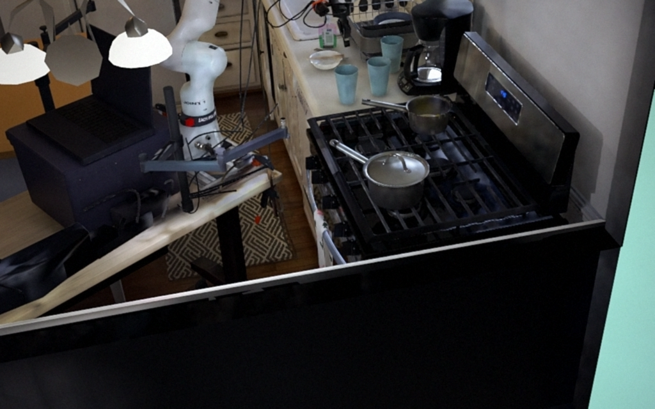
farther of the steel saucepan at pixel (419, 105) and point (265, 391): The steel saucepan at pixel (419, 105).
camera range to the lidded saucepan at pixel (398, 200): 2.37m.
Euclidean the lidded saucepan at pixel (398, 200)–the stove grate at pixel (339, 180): 0.25m.
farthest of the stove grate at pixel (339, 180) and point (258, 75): Point (258, 75).
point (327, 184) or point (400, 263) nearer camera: Point (400, 263).
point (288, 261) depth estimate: 3.72m.
